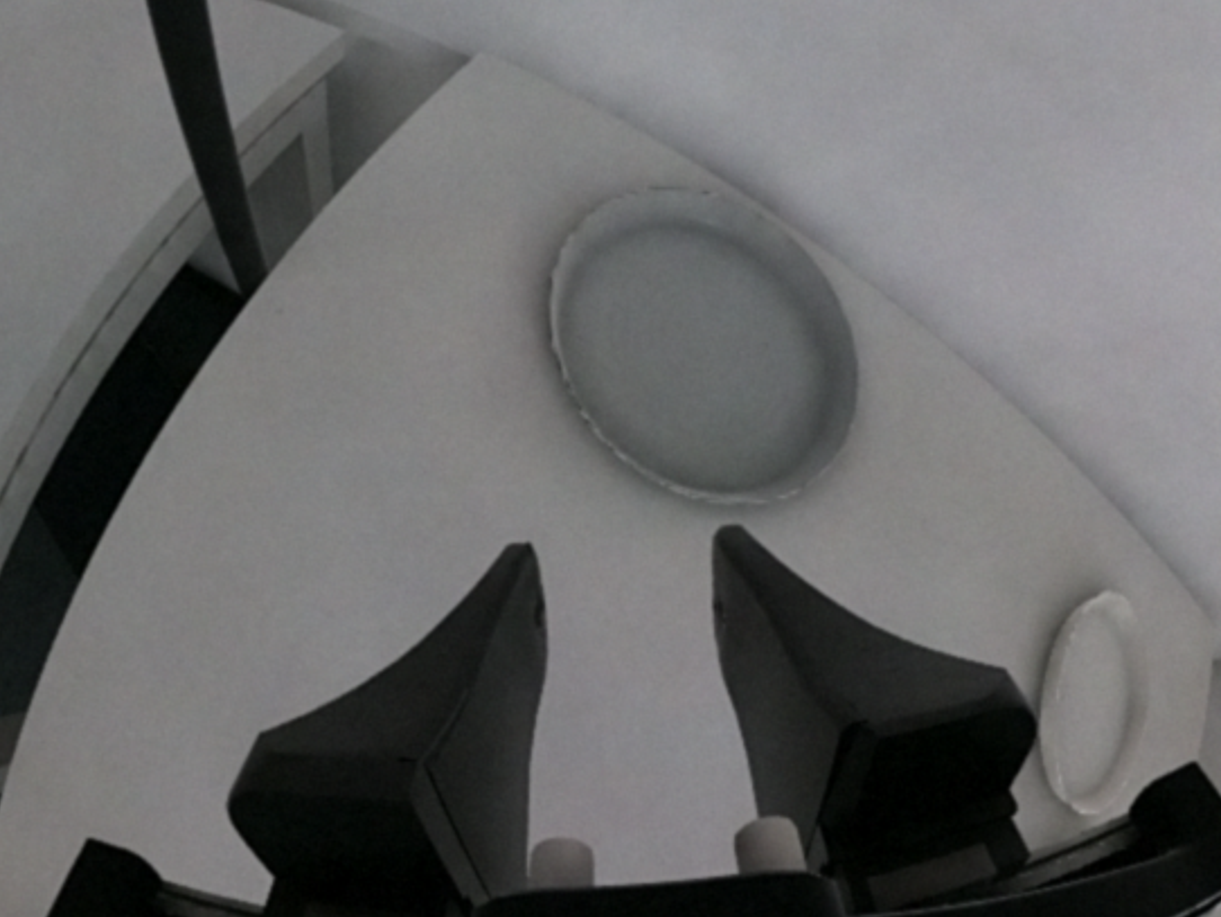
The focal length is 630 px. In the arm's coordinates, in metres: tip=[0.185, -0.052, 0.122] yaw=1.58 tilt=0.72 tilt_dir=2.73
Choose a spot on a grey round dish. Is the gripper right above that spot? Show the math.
Grey round dish: at (760, 377)
Spot straight below the gripper: (501, 601)
Error right in the picture ~ 0.146 m
Error up in the picture ~ 0.114 m
Picture right, in the arm's axes = (cos(yaw), sin(yaw)) = (cos(1.58), sin(1.58)) = (-0.009, 1.000)
Picture up, in the arm's axes = (-sin(yaw), cos(yaw)) = (-1.000, -0.009)
Move = error right * picture right + error up * picture up = 0.146 * (-0.009, 1.000) + 0.114 * (-1.000, -0.009) = (-0.115, 0.145) m
Goal = tip + move = (0.185, -0.052) + (-0.115, 0.145) = (0.070, 0.093) m
Length of the move = sqrt((-0.115)**2 + 0.145**2) = 0.185 m
Lined up (within 0.02 m)? 0.185 >= 0.02, so no
